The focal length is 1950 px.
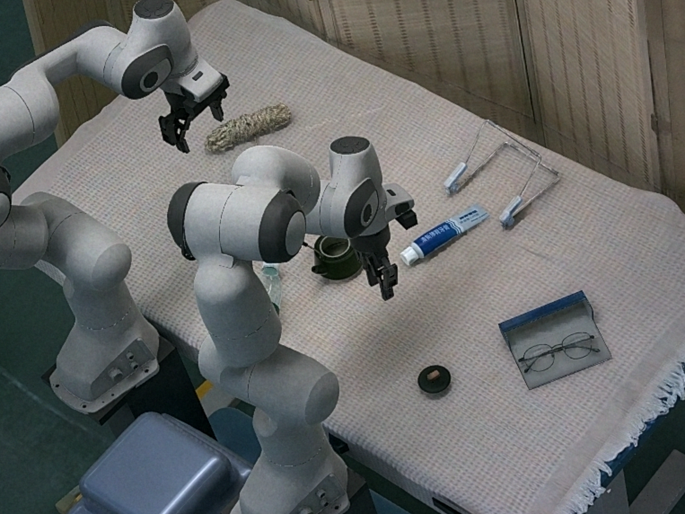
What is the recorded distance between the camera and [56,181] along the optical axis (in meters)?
4.044

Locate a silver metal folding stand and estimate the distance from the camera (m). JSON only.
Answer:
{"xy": [510, 211], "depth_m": 3.710}

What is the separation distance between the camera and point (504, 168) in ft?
12.563

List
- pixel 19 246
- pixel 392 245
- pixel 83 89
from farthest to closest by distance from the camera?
pixel 83 89 > pixel 392 245 > pixel 19 246

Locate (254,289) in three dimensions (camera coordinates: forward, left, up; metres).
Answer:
(2.972, 0.134, -0.050)

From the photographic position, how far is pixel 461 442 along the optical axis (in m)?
3.453

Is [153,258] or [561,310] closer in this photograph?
[561,310]

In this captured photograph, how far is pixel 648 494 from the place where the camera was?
4165mm

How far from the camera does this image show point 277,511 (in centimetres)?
333.8

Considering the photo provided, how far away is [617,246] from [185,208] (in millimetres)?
1027

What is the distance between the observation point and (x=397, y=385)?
140.02 inches

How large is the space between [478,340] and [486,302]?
0.087 m

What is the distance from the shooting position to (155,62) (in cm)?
334.4

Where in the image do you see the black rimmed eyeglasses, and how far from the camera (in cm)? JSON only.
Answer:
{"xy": [540, 360], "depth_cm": 351.3}

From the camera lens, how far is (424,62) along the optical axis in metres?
4.191

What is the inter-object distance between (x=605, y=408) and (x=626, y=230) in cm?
40.2

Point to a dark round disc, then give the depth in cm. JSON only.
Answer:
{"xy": [438, 377], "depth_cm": 352.5}

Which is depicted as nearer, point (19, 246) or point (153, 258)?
point (19, 246)

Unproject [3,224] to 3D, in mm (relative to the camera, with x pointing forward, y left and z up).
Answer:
(3163, 551, 53)

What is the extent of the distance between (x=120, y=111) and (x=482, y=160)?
0.807 m
